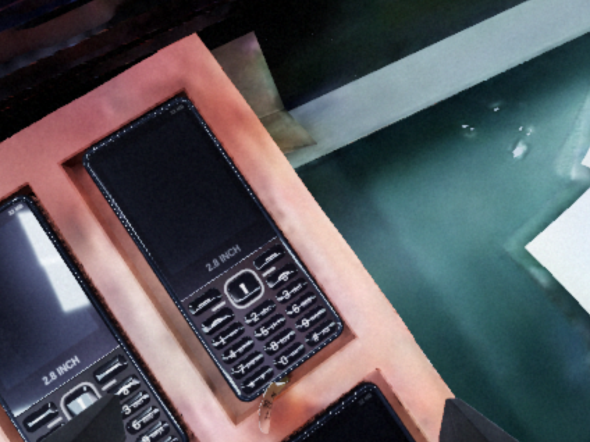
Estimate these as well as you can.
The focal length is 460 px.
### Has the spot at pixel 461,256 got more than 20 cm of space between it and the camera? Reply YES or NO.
YES

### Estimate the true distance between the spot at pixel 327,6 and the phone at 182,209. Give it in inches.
8.5 in

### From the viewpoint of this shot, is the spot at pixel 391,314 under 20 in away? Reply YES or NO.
YES

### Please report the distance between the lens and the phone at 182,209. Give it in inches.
7.6 in

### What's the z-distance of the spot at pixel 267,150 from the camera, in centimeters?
20.1 cm

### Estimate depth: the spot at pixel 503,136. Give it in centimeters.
32.8 cm

